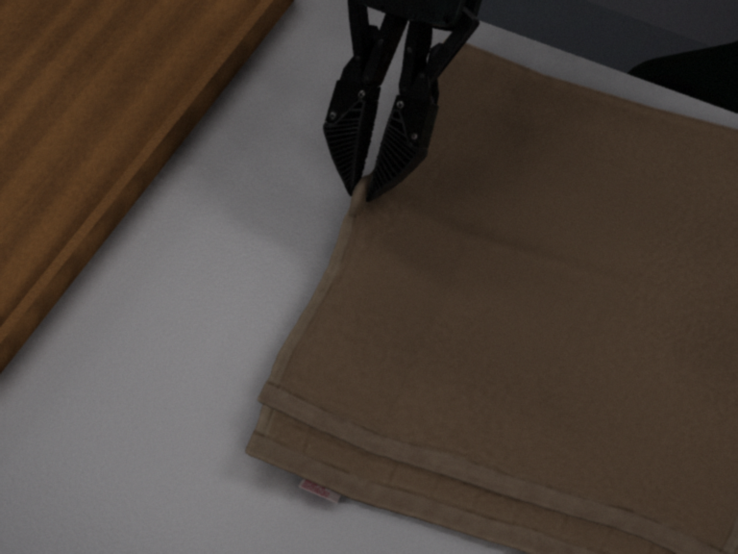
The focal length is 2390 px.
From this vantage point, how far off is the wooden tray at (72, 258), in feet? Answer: It's roughly 5.5 feet from the lens.
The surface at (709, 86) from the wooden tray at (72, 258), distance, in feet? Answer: Around 3.1 feet.
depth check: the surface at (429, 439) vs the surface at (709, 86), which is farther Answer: The surface at (709, 86), it's more distant.
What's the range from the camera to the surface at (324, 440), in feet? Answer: I'd say 5.1 feet.
